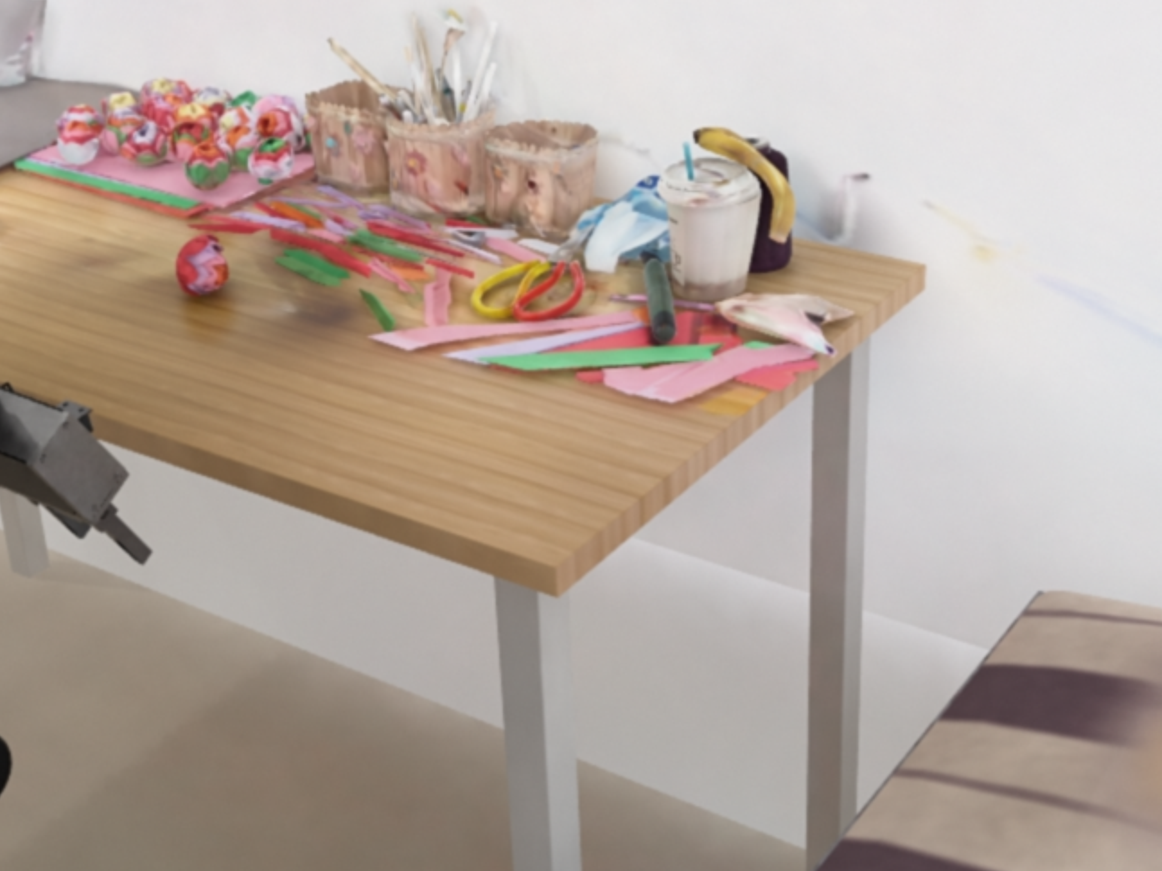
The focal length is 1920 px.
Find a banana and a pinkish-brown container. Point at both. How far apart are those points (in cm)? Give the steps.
Banana: at (751, 158), depth ≈ 168.3 cm
Pinkish-brown container: at (548, 153), depth ≈ 184.6 cm
Offset in the image plane ≈ 17.6 cm
Depth offset = 184.6 − 168.3 = 16.3 cm
Distance = √(offset in the image plane² + depth offset²) = √(17.6² + 16.3²) = 24.0 cm
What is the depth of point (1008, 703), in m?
1.551
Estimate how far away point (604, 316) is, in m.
1.698
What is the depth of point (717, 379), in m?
1.571
